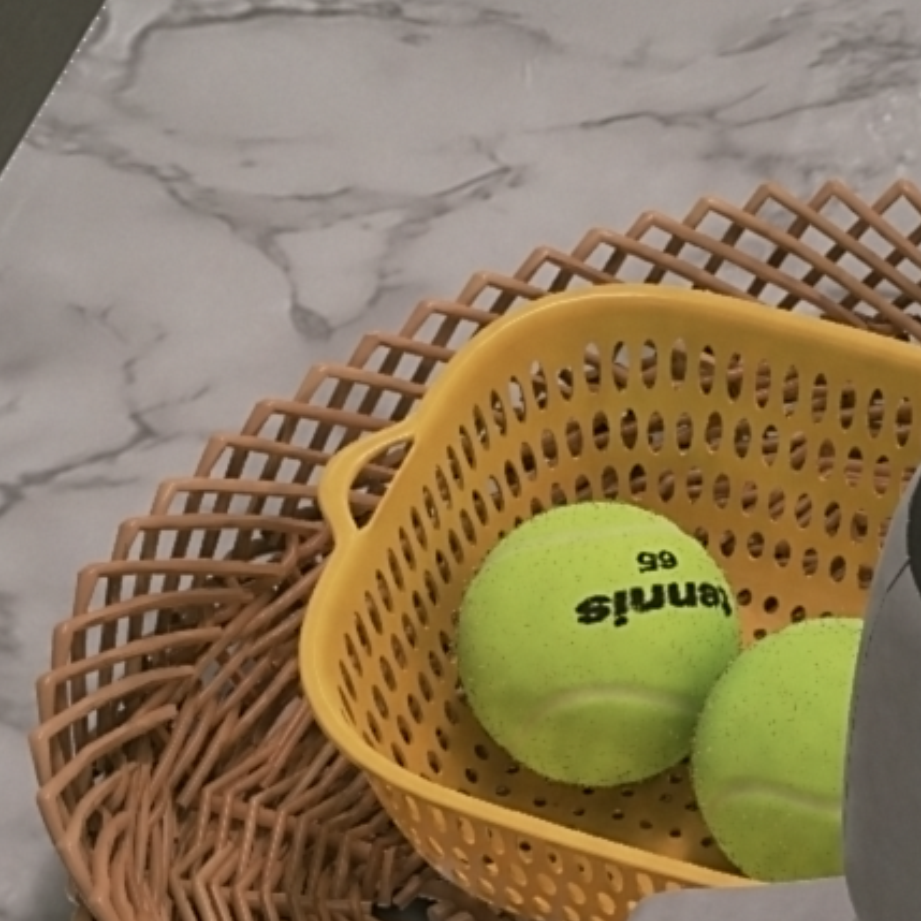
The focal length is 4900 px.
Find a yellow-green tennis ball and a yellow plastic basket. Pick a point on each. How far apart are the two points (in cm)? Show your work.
Yellow-green tennis ball: at (600, 587), depth ≈ 104.8 cm
Yellow plastic basket: at (793, 342), depth ≈ 109.2 cm
Offset in the image plane ≈ 7.0 cm
Depth offset = 109.2 - 104.8 = 4.4 cm
Straight-line distance = √(offset in the image plane² + depth offset²) = √(7.0² + 4.4²) = 8.3 cm
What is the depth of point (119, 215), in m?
1.244
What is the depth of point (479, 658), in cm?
106.0
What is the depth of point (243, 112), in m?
1.269
